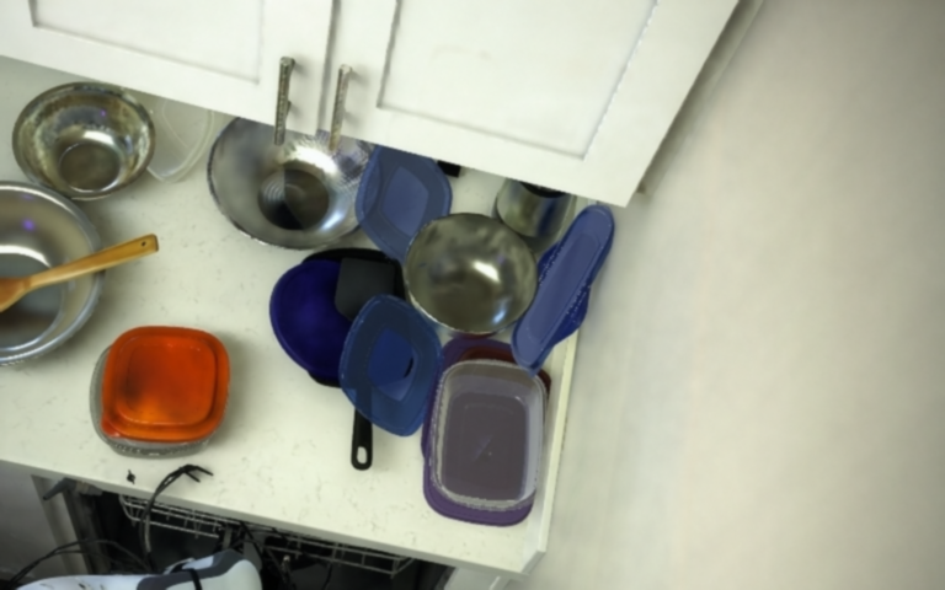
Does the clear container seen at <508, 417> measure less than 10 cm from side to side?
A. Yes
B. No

B

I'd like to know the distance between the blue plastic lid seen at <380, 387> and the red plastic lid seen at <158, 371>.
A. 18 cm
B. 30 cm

B

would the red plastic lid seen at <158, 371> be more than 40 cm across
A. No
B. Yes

A

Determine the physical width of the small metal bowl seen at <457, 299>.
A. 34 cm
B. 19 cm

B

